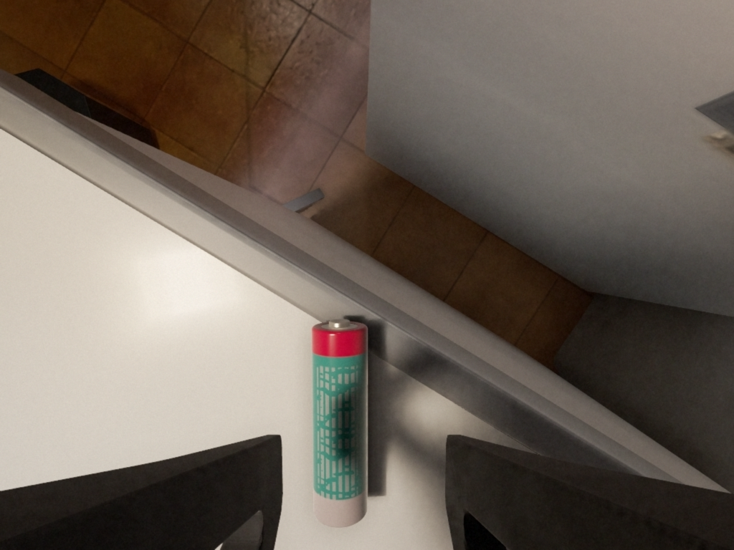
**What distance is the green battery located at <328, 363> from the camera at? (Unit: m)**
0.098

**What distance is the surface at <403, 185> from the camera at? (Unit: m)**
0.938

**What distance is the surface at <465, 163> from the camera at? (Unit: m)**
0.596

**What distance is the surface at <8, 361> from the camera at? (Unit: m)**
0.112

**What distance is the surface at <91, 140> from the camera at? (Unit: m)**
0.109

**What distance is the surface at <425, 122> from the camera at? (Unit: m)**
0.539

**Which of the surface at <359, 533> and the surface at <680, 424> is the camera farther from?**
surface at <680, 424>

